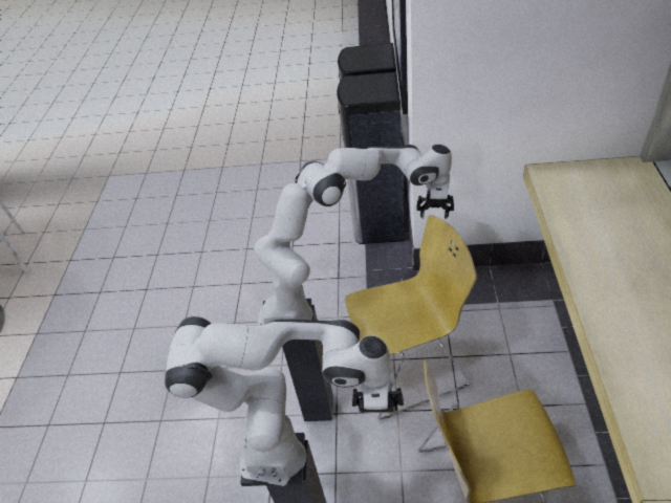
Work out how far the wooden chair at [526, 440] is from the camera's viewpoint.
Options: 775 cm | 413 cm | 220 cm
220 cm
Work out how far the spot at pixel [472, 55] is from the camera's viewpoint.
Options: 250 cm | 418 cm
250 cm
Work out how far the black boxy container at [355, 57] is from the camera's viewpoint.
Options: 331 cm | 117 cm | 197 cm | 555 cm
331 cm
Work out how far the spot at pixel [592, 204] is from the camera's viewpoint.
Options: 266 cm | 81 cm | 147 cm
266 cm
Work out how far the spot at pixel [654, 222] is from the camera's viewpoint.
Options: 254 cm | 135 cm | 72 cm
254 cm
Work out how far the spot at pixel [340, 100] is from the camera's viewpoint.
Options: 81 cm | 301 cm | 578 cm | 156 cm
301 cm
